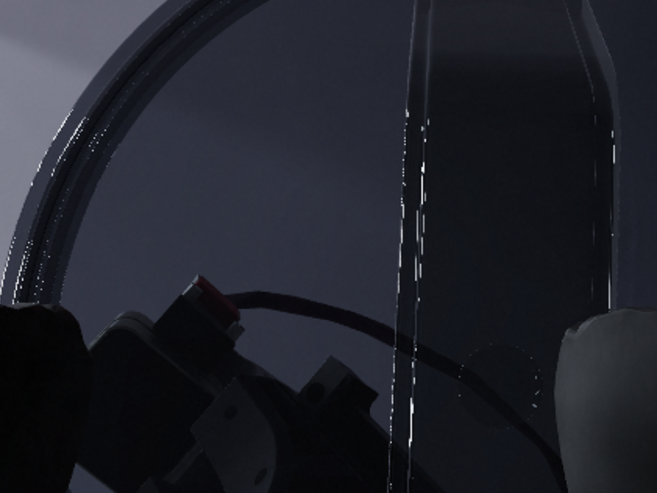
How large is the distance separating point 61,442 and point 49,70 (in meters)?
0.862

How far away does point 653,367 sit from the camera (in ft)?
0.229

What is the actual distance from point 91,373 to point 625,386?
54mm

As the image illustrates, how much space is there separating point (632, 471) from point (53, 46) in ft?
2.956

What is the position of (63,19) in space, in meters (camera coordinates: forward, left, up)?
(0.909, 0.247, 0.211)

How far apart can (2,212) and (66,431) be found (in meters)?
0.841

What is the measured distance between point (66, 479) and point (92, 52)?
2.764ft

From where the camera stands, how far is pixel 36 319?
8.5cm

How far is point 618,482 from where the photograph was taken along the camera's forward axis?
3.10 inches

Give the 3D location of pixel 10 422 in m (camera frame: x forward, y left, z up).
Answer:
(0.080, 0.026, -0.014)

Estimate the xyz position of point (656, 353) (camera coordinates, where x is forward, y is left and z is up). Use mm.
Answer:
(69, -24, -8)

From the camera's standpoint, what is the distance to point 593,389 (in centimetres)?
8.6

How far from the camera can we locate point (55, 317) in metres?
0.089

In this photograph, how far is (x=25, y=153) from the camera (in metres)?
0.894

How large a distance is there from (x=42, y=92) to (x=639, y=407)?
2.919 feet

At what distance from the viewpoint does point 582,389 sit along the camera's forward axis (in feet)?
0.293

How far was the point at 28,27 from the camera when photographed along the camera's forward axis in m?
0.921

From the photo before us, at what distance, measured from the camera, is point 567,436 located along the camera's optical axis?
0.095 meters
